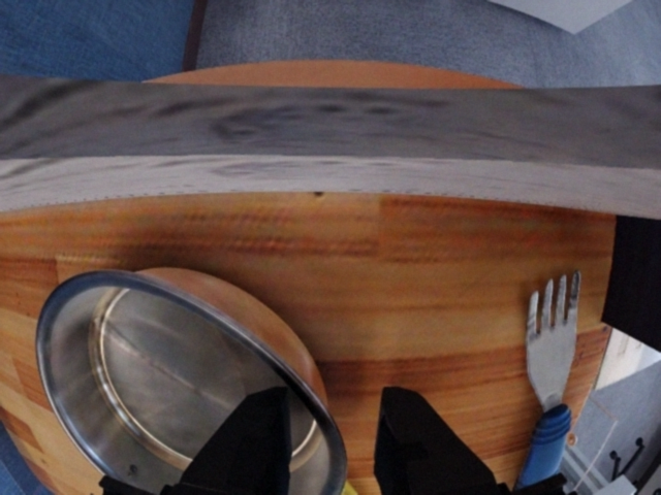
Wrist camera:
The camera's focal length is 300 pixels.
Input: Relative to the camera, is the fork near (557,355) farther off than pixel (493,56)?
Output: no
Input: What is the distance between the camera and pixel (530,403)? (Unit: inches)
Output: around 3.6 inches
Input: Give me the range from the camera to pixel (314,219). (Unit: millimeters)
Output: around 79 millimeters
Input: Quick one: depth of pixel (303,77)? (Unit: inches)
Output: around 2.9 inches
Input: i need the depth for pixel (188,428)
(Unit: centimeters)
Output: around 9.0 centimeters
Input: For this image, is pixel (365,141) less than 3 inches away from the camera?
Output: yes
